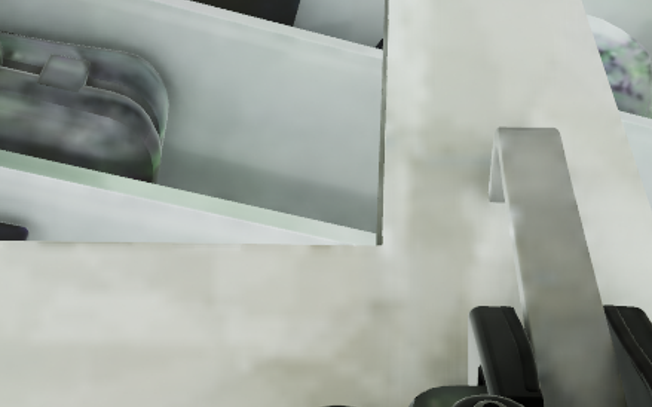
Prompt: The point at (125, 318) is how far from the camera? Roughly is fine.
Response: 0.19 meters.

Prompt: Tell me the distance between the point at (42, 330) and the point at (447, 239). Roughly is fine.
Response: 0.09 meters.

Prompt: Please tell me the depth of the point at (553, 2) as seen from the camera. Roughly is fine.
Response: 0.29 meters.

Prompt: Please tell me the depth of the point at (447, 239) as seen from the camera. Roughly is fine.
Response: 0.21 meters.

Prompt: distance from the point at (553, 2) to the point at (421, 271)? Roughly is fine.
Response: 0.13 meters.

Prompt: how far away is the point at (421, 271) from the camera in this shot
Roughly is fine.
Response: 0.20 meters.

